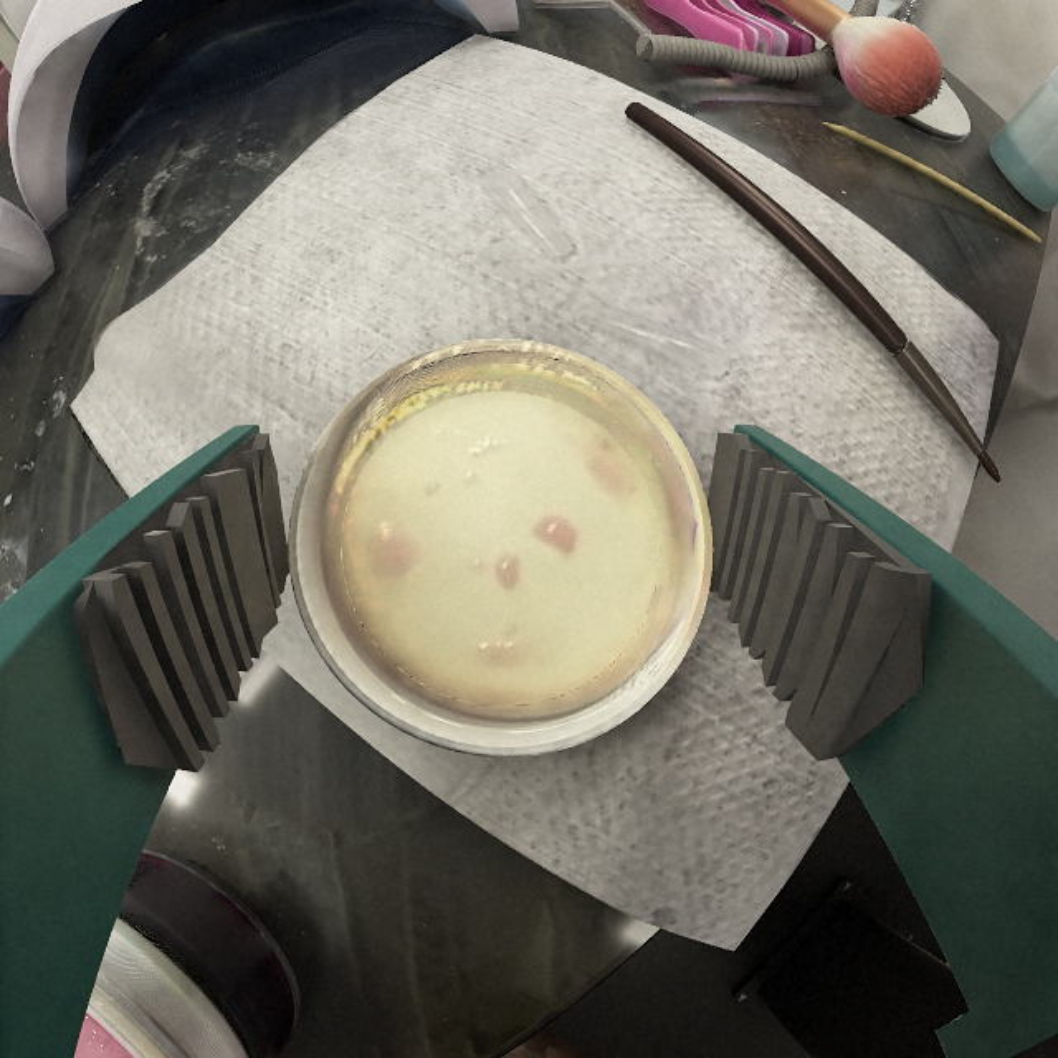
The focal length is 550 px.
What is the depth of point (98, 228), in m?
0.122
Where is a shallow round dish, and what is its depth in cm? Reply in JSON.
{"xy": [435, 533], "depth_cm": 8.4}
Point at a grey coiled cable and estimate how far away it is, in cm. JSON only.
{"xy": [700, 53], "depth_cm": 13.5}
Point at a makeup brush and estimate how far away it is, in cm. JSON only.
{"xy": [885, 66], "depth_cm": 11.2}
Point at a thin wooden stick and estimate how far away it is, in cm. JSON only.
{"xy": [865, 139], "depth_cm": 14.3}
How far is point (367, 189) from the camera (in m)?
0.123
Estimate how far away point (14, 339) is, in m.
0.113
